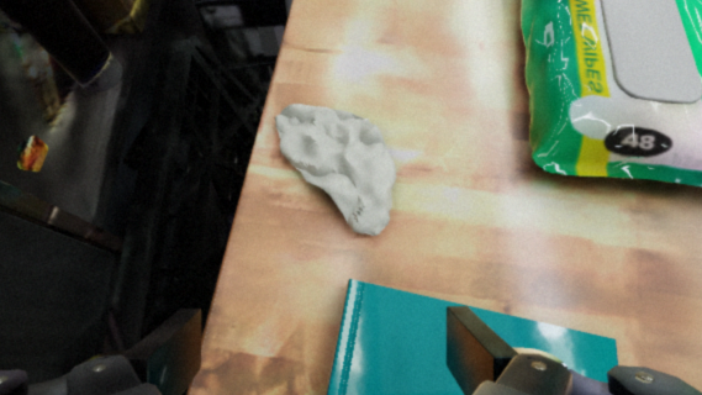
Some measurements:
Q: Can the hand, opened 5cm, get around the crumpled white tissue located at [347, 164]?
A: Nope
Q: Length of the crumpled white tissue located at [347, 164] (longest side)? Answer in centimeters. Round it.
A: 11cm
Q: Would you say the black flask located at [47, 16] or the crumpled white tissue located at [347, 164] is farther from the camera?
A: The black flask
